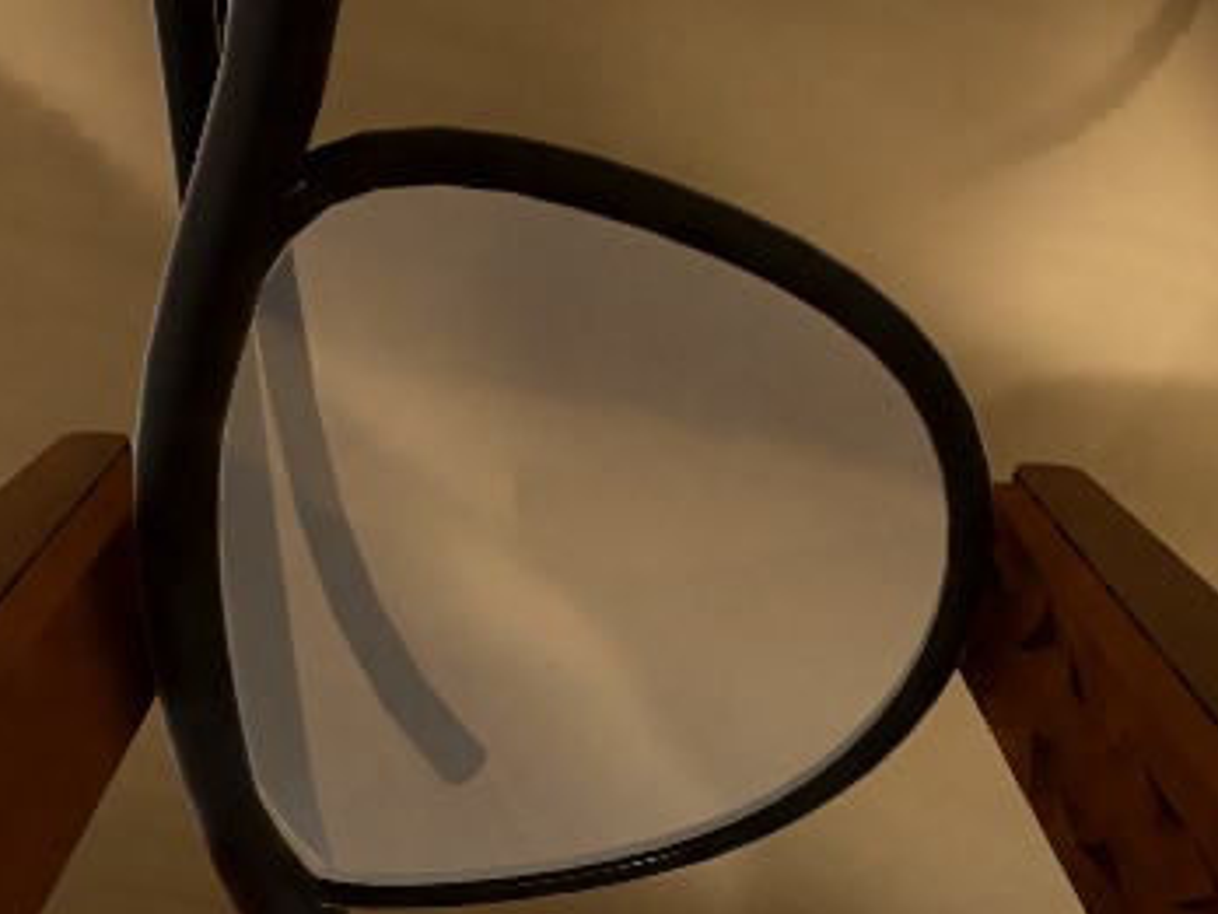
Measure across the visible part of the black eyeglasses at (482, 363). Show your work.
Real span ≈ 3.9 cm
Edges: (143, 368), (947, 357)
Span in pixels = sqrt((947 - 143)^2 + (368 - 357)^2) = 804 px
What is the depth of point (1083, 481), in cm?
6.3
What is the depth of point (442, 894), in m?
0.077
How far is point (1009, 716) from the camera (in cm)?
5.8
